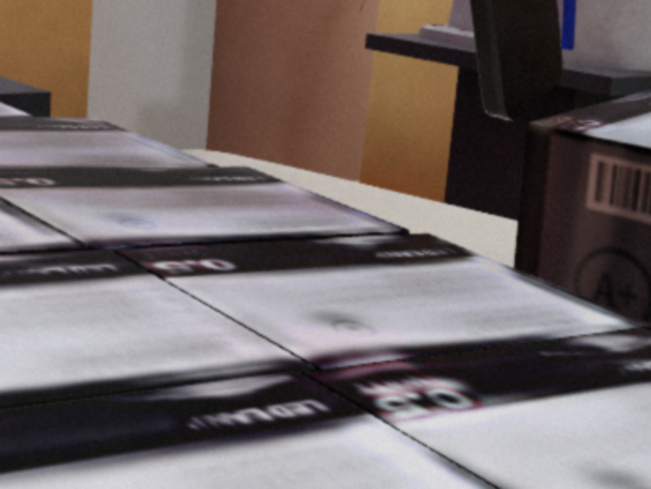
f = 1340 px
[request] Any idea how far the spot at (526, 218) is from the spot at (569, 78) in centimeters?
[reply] roughly 66.6cm
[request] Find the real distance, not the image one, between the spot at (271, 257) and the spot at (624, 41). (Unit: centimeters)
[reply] approx 80.4cm
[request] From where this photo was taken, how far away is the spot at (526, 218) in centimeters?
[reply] Somewhere near 25.0cm.
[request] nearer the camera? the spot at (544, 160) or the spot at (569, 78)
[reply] The spot at (544, 160).
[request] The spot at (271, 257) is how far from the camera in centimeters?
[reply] It's roughly 15.7cm from the lens.
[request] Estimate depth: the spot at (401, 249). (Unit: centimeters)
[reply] It's roughly 17.1cm from the lens.
